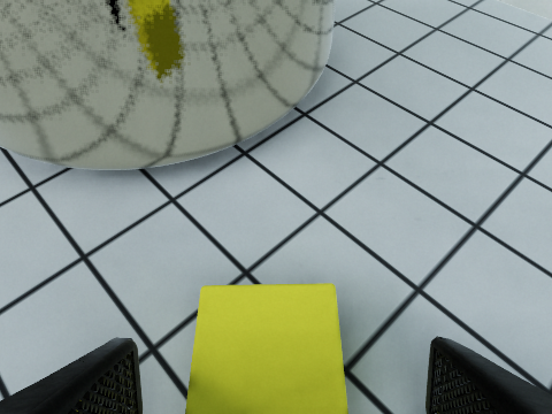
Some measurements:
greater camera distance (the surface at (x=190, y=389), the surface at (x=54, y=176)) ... The surface at (x=54, y=176).
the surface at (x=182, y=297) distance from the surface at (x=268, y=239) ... 1.5 inches.
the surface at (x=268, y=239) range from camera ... 5.9 inches.
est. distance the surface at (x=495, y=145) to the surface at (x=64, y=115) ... 7.0 inches.
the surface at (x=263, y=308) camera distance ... 3.8 inches.
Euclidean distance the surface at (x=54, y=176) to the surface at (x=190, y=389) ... 5.0 inches.
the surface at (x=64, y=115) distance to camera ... 5.4 inches.
